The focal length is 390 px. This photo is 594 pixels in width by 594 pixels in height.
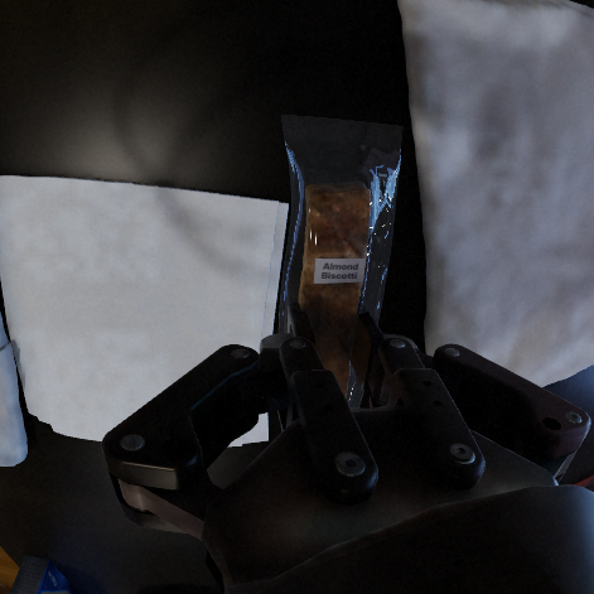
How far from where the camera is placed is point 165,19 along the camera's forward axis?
0.149 metres

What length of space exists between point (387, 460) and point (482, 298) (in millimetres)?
157

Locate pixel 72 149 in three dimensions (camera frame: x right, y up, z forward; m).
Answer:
(-0.114, 0.076, 0.168)

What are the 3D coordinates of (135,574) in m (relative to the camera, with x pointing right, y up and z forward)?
(-0.173, -0.306, 0.331)

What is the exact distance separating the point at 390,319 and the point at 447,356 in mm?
104

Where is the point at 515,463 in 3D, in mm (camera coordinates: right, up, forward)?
(53, -40, 79)

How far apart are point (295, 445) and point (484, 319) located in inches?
6.70

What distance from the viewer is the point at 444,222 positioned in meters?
0.189

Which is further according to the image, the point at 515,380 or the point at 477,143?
the point at 477,143

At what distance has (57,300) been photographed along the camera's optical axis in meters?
0.196

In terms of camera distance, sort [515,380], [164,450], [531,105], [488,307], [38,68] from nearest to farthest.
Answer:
[164,450] → [515,380] → [38,68] → [531,105] → [488,307]

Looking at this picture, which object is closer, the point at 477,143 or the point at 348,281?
the point at 348,281

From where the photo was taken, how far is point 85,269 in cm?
19.1

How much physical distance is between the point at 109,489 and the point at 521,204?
35.5 cm

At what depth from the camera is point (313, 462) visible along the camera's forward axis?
7.7 cm

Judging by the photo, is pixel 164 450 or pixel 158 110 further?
pixel 158 110

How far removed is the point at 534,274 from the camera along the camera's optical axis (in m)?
0.207

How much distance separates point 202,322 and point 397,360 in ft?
0.404

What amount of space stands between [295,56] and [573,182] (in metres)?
0.174

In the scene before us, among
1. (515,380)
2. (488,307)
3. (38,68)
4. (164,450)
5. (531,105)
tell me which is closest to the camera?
(164,450)

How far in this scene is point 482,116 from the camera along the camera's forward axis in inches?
6.70

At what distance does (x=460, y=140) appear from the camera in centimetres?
17.4

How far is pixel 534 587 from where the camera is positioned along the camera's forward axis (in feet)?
0.086
